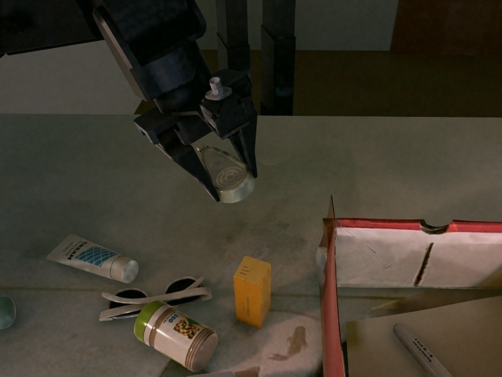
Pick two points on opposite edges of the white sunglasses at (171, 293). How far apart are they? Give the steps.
True size: about 11.2 cm
Edge pixels: (106, 306), (207, 287)
Apparent size = sqrt((207 - 106)^2 + (306 - 287)^2) = 103 px
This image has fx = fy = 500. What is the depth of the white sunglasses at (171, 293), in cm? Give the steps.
Distance from the camera = focal length * true size / apparent size = 500 * 11.2 / 103 = 54.4 cm
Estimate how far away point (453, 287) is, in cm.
55.2
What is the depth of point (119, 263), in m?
0.553
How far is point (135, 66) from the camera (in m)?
0.393
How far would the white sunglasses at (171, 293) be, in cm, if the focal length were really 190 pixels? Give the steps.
Distance from the camera = focal length * true size / apparent size = 190 * 11.2 / 103 = 20.7 cm
